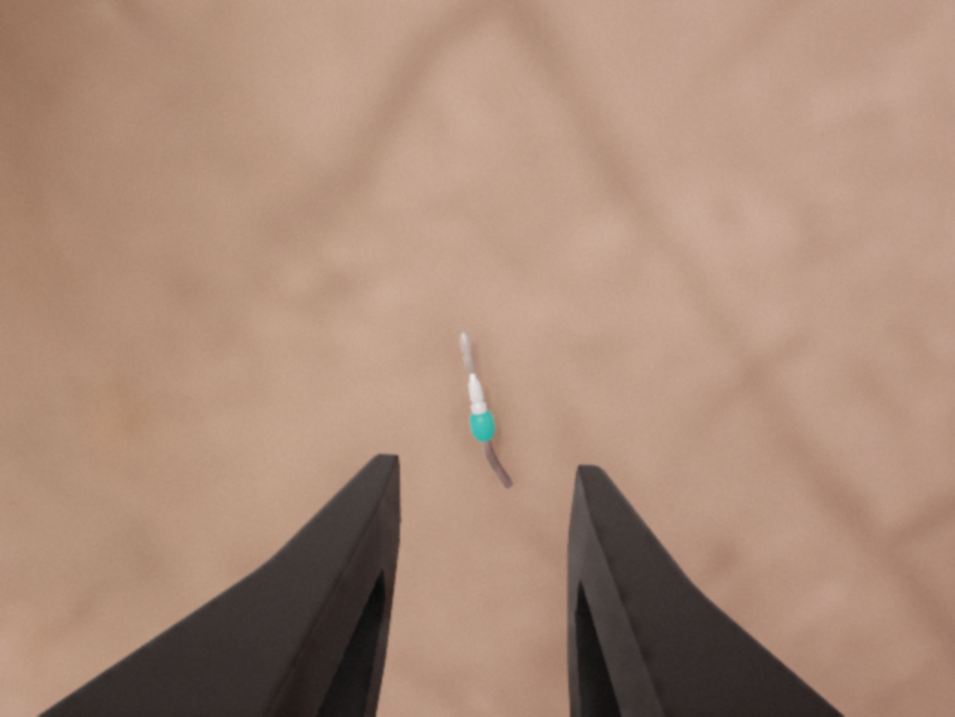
1. how far is the teal-tipped connector off the gripper centerline, left or right (cm)? Tell me briefly.
Close to 0.3 cm left.
2. Camera-to-teal-tipped connector range (cm)? Answer in a sentence.
I'd say 15.2 cm.
3. How much lateral travel brings the tool tip in line with the spot at pixel (470,393) (cm)? Tell me briefly.
About 0.4 cm left.
4. How far ahead of your fingertips is the spot at pixel (470,393), counting only the way the gripper faces (cm)? Tell me briefly.
About 3.8 cm along the axis.
5. I need the approach-axis distance from the fingertips to the spot at pixel (488,421). In cm, please. Answer in a sentence.
I'd say 3.6 cm.
